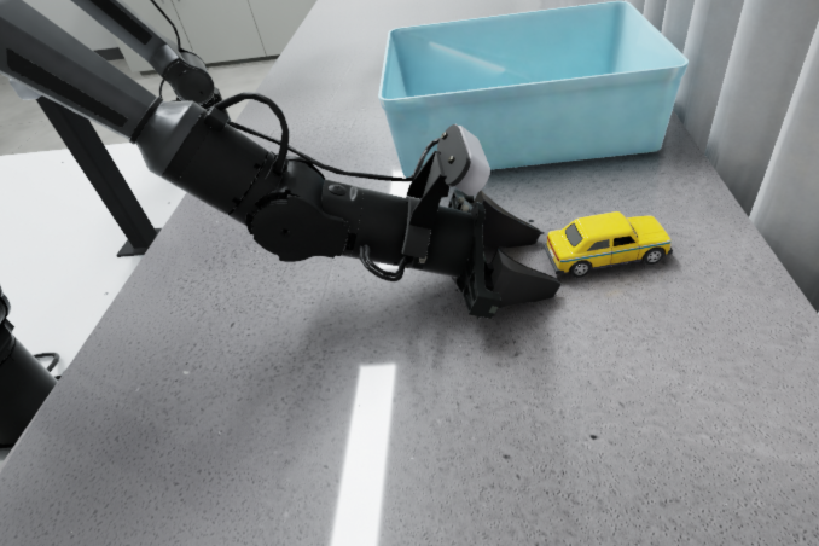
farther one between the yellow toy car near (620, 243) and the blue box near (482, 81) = blue box
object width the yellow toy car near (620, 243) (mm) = 46
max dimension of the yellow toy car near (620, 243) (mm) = 105
